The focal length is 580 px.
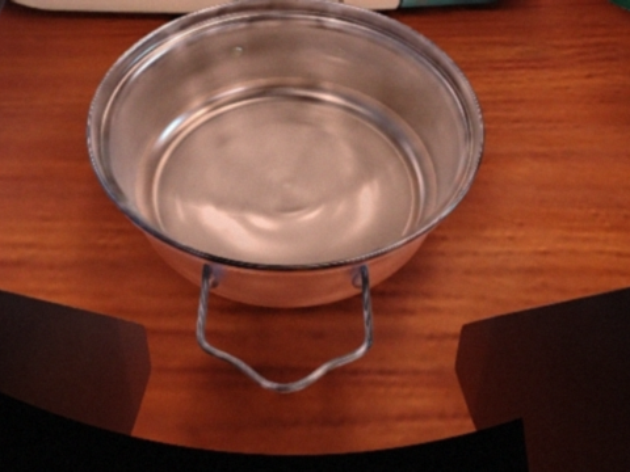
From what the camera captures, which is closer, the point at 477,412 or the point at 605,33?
the point at 477,412

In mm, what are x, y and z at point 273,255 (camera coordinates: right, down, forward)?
(-11, 5, 157)

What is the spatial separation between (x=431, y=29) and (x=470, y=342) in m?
0.152

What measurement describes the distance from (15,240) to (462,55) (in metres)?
0.163

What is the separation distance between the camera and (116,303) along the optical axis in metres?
0.149

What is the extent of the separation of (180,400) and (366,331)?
0.049 meters

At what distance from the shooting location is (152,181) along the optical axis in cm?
17.1

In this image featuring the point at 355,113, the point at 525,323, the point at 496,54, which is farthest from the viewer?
the point at 496,54

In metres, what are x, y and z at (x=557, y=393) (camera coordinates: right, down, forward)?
(0.031, 0.021, 0.077)

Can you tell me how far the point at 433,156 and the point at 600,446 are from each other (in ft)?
0.373

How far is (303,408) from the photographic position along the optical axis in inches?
5.29

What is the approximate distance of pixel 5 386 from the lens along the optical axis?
6.2 cm

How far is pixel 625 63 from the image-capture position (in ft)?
0.707

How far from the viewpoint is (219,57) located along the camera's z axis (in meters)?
0.182

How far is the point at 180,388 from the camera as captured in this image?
13.6 centimetres

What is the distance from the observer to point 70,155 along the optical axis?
0.587ft

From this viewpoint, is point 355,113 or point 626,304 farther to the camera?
point 355,113

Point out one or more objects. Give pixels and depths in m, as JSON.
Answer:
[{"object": "silver pot", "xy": [264, 194], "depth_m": 0.170}]
